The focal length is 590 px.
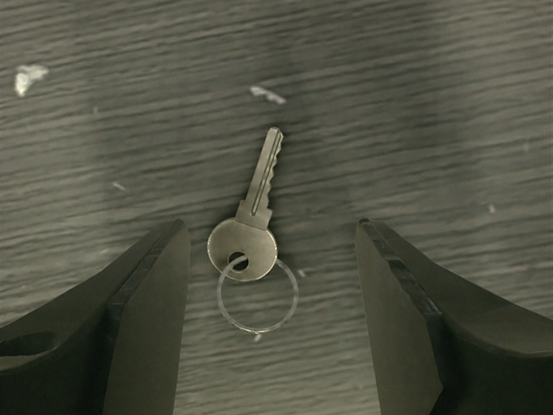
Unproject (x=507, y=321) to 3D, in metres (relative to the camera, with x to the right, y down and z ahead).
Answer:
(0.032, 0.016, 0.082)

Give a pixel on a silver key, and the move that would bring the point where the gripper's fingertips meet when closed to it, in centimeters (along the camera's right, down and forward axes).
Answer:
(242, 239), offset (-0.8, 0.7, 2.1)

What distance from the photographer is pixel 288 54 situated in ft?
0.519

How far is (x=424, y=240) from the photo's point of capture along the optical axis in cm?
16.8

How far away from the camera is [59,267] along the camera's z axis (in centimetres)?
17.1

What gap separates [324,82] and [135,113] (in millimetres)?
52

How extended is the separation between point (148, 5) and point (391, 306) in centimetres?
10.2

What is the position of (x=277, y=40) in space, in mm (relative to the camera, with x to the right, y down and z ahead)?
(0, -44, 157)

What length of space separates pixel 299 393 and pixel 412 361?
89 mm

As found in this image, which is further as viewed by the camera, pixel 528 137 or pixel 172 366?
pixel 528 137

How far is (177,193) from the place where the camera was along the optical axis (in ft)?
0.544

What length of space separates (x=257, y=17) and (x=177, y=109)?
0.033m

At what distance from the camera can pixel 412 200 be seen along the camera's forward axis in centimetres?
16.6

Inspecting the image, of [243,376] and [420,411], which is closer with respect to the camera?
[420,411]

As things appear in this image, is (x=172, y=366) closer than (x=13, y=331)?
No

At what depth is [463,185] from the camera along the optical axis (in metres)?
0.165

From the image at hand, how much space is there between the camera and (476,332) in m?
0.076

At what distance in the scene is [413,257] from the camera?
0.115 m
